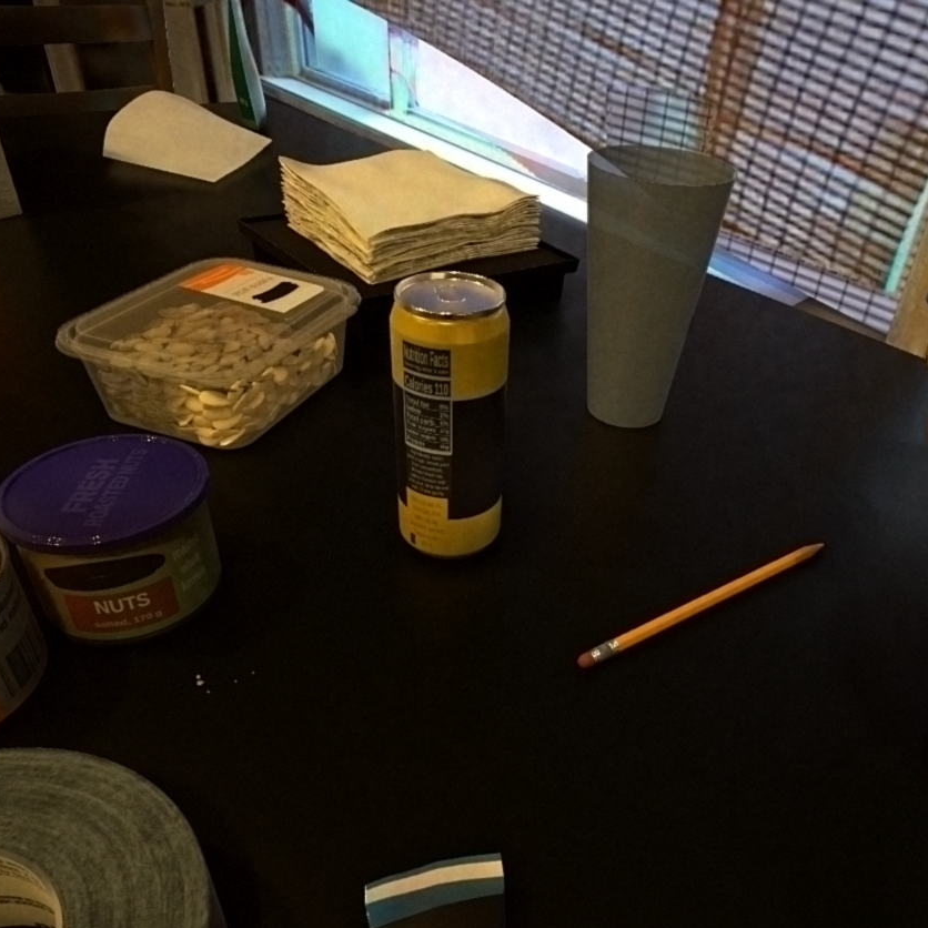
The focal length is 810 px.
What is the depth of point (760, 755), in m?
0.36
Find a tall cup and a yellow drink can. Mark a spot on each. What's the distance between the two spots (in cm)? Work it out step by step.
Tall cup: pixel (647, 299), depth: about 51.2 cm
Yellow drink can: pixel (443, 434), depth: about 39.7 cm
Difference in the image plane: about 15.1 cm
Depth difference = 51.2 - 39.7 = 11.5 cm
Distance = sqrt(difference in the image plane^2 + depth difference^2) = sqrt(15.1^2 + 11.5^2) = 19.0 cm
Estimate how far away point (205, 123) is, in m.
1.06
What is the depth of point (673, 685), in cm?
39.3
